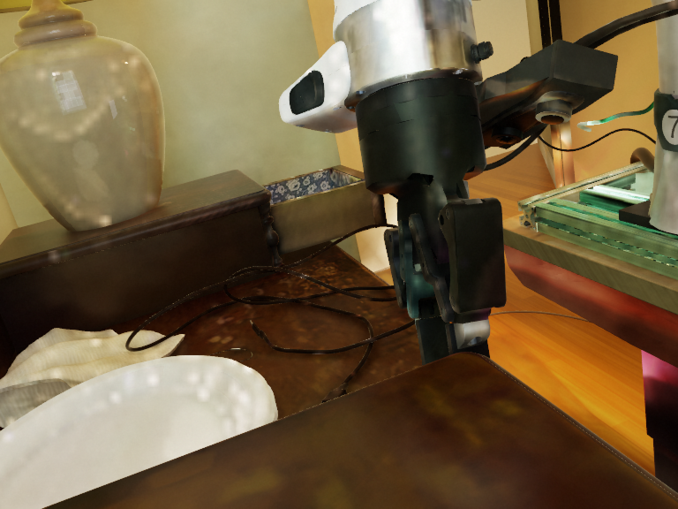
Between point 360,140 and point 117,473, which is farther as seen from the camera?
point 117,473

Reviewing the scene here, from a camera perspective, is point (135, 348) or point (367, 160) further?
point (135, 348)

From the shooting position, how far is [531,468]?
0.225 metres

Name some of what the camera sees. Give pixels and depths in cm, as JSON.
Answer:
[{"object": "black cable", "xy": [337, 391], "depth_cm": 50.6}, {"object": "table lamp", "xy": [60, 136], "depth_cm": 70.4}]

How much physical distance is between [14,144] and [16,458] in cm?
41.1

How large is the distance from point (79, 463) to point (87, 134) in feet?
1.367

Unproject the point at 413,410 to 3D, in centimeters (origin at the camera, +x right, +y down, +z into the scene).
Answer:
(3.4, 7.1, 27.3)

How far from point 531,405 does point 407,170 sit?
5.80 inches

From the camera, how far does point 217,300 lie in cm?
78.9

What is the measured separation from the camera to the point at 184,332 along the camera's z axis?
0.710 metres

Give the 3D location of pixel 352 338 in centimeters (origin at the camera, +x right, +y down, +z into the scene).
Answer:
(1.4, 8.6, 60.9)

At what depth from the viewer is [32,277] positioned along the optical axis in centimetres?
73.3

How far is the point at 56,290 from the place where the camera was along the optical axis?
0.747 m

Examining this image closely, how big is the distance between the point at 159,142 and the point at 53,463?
1.542ft

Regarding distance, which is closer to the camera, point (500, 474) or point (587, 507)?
point (587, 507)

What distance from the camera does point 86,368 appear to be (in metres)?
0.594

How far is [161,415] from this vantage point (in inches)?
19.62

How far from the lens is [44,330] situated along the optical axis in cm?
75.4
